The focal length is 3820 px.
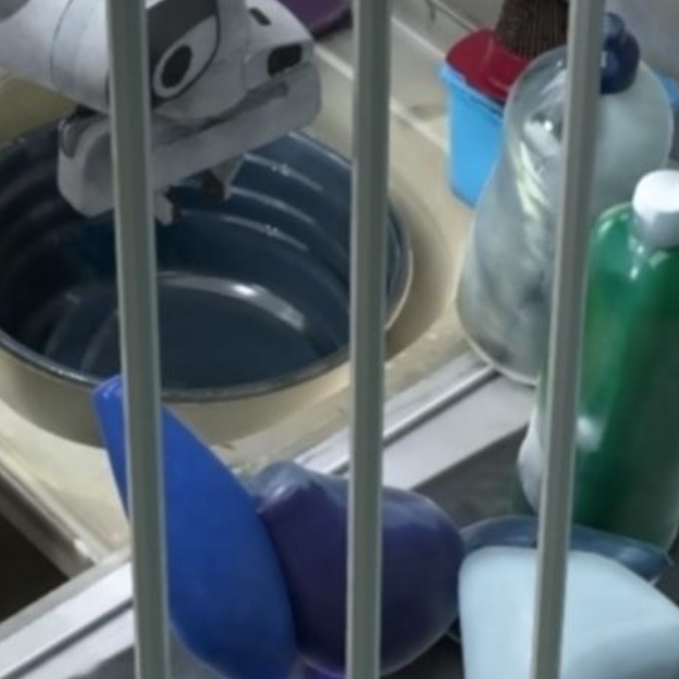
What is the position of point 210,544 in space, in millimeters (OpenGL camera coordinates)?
(-83, -132, -2466)

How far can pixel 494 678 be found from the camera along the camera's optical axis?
2384 millimetres

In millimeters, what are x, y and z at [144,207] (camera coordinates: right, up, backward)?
(-79, 54, -1557)

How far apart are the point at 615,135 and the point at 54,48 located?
417 millimetres

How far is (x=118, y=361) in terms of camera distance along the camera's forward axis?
3.15 m

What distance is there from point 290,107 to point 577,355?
2.951 feet

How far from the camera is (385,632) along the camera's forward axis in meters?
2.54

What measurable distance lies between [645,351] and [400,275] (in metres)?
0.51

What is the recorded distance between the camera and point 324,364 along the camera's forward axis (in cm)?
292.7

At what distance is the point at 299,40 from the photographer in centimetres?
266.7

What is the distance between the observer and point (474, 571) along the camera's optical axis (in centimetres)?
245.2

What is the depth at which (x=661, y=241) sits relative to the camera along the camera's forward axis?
250.9cm

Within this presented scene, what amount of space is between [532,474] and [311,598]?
24.9cm

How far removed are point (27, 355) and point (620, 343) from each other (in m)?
0.57

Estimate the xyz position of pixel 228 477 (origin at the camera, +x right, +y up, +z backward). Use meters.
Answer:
(-0.072, -0.089, -2.476)

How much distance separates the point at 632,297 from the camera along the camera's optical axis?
2.51 m

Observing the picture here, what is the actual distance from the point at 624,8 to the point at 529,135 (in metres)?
0.28

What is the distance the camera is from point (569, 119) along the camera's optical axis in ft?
5.74
